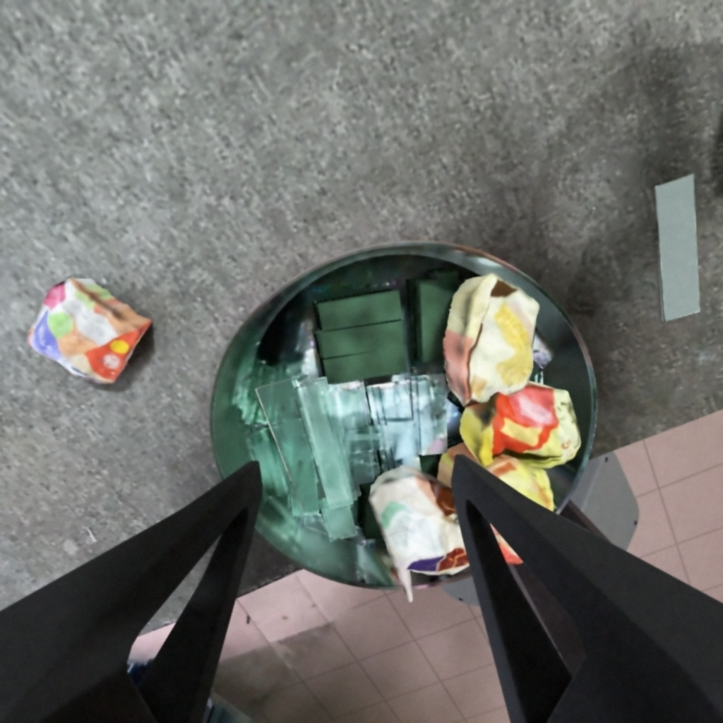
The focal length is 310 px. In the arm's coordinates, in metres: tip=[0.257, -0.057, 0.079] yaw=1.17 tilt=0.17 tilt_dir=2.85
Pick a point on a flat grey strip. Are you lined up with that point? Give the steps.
Flat grey strip: pixel (674, 284)
Spot straight below the gripper: (360, 384)
Gap right in the image ≈ 0.227 m
Gap up in the image ≈ 0.068 m
Image right, in the arm's axes = (cos(yaw), sin(yaw)) = (cos(1.17), sin(1.17)) = (0.390, 0.921)
Image up, in the arm's axes = (-sin(yaw), cos(yaw)) = (-0.921, 0.390)
Move = gap right * image right + gap up * image up = 0.227 * (0.390, 0.921) + 0.068 * (-0.921, 0.390) = (0.026, 0.236) m
New position = tip + move = (0.257, -0.057) + (0.026, 0.236) = (0.283, 0.179) m
Length of the move = sqrt(0.026^2 + 0.236^2) = 0.237 m
Lined up (within 0.02 m)? 0.237 >= 0.02, so no
